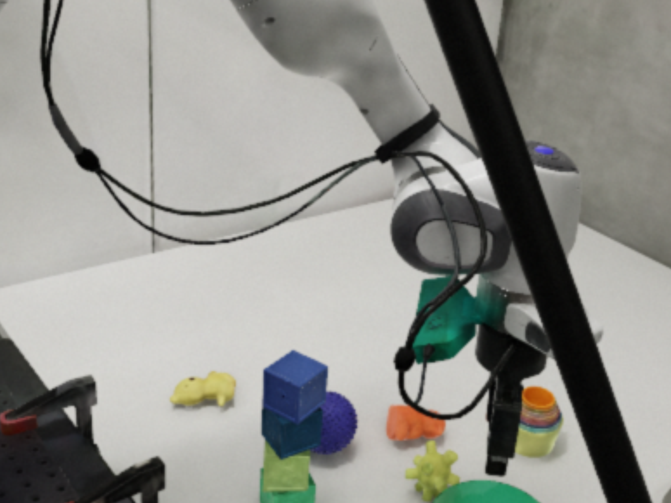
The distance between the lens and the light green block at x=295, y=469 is 40.9 inches.
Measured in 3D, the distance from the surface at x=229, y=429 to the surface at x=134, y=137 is 23.9 inches.
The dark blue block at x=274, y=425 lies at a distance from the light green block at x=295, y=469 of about 2.5 inches.
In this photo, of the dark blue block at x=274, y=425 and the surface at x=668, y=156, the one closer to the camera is the dark blue block at x=274, y=425.
